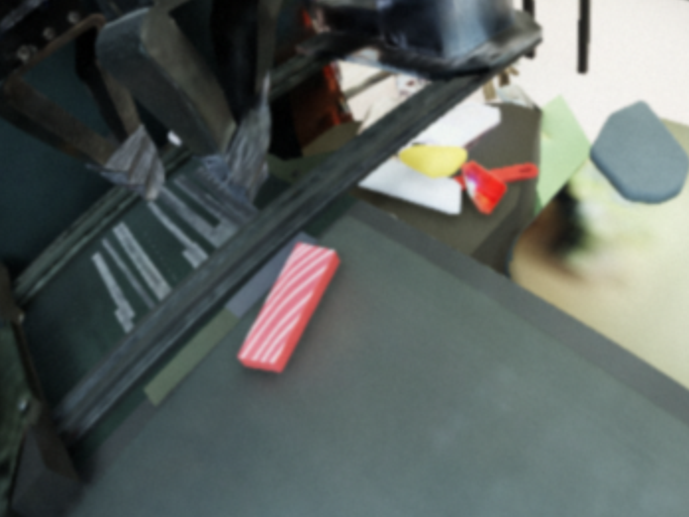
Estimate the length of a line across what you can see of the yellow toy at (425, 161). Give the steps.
Real size ≈ 8.8 cm
Edge pixels: (401, 161), (464, 161)
Apparent size = 464 − 401 = 63 px
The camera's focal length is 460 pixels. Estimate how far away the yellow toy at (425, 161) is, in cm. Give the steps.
Depth = focal length × real size / apparent size = 460 × 8.8 / 63 = 64.3 cm
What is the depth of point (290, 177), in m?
0.319
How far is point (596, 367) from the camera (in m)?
0.194
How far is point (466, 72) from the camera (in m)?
0.319
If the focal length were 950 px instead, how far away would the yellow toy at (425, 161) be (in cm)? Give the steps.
Depth = focal length × real size / apparent size = 950 × 8.8 / 63 = 132.7 cm
